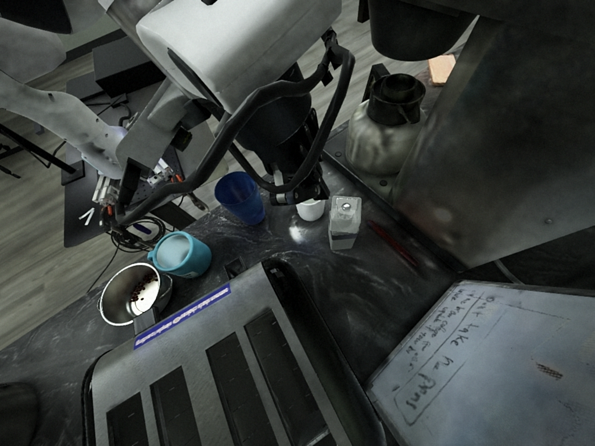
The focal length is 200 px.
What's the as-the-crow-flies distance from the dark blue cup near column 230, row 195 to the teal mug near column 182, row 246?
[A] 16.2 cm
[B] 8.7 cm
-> A
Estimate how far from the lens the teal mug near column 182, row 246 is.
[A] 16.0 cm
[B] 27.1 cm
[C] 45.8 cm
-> C
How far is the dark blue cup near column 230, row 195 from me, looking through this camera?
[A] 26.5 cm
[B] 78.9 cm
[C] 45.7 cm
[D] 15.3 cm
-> C
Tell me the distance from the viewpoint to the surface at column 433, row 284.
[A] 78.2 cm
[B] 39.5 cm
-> B
